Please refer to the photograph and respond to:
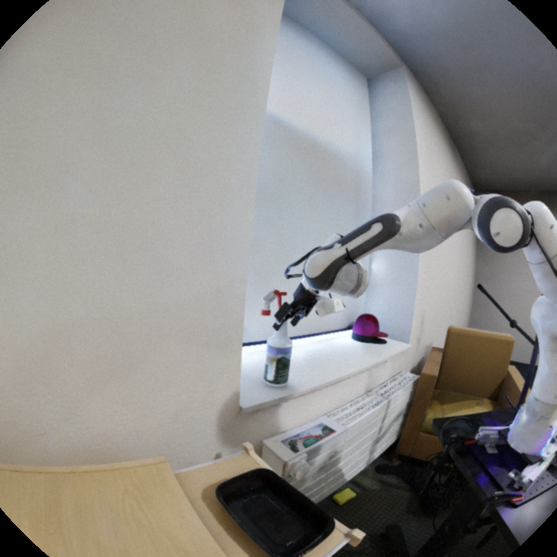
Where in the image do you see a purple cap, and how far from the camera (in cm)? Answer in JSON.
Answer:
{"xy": [363, 323], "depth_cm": 140.7}

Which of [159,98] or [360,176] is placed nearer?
[159,98]

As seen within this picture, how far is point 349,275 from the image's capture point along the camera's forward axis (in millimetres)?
560

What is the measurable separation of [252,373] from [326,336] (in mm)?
722

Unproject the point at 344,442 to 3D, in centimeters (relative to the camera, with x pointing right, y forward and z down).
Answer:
(25.7, 79.5, 63.7)

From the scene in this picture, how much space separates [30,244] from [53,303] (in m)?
0.126

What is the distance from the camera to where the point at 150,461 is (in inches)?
15.10

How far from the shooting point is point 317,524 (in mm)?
302

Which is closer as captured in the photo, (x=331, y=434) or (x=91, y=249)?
(x=91, y=249)

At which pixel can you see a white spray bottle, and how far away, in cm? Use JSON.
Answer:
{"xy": [273, 357], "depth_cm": 77.1}

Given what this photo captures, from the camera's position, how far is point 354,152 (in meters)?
1.464

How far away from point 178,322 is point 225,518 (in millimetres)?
434

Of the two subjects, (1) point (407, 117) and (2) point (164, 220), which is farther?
(1) point (407, 117)

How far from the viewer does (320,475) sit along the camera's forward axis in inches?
28.92

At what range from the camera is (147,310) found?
473mm

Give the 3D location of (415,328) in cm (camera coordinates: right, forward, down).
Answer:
(90.7, 144.6, 33.3)

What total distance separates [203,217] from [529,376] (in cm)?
114.8

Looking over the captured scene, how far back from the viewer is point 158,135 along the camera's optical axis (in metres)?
0.441

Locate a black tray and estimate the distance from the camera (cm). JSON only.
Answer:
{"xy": [249, 502], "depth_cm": 35.7}

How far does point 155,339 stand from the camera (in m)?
0.486
